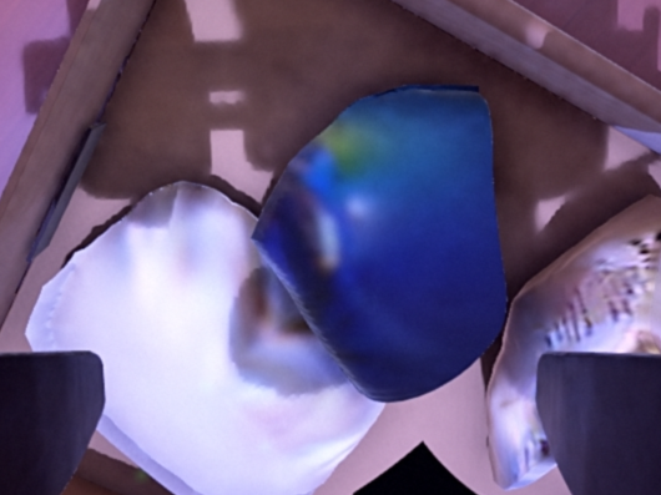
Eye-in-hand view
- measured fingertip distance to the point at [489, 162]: 9.3 cm
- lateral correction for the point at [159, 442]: 4.7 cm left
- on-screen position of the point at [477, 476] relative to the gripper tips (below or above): below
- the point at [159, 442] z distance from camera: 21.2 cm
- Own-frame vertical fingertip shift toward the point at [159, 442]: down
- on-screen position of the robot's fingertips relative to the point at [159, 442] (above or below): above
